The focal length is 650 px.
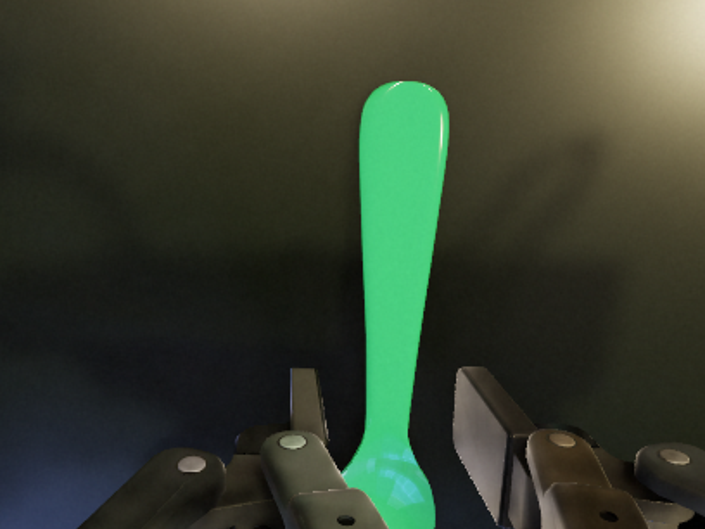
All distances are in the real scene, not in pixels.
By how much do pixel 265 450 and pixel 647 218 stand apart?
0.418 ft

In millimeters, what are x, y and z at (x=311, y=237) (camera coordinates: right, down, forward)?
(-11, -7, 175)

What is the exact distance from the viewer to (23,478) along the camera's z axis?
18.7cm

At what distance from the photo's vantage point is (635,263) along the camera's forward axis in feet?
0.62

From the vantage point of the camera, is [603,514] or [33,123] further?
[33,123]

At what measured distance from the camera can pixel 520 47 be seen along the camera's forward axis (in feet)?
0.55

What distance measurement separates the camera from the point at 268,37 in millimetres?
159

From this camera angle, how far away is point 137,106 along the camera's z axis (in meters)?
0.16

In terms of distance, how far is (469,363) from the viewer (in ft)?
0.63

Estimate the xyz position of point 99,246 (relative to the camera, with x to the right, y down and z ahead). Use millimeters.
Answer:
(-68, -5, 169)

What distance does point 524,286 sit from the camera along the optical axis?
7.35 inches

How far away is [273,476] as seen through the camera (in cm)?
10.6

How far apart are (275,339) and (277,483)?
3.17 inches

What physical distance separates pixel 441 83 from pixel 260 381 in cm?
9.5

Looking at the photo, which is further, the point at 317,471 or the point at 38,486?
the point at 38,486

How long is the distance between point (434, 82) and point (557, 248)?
2.26 inches

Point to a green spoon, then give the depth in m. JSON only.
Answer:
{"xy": [393, 191], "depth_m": 0.168}

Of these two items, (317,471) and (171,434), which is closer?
(317,471)
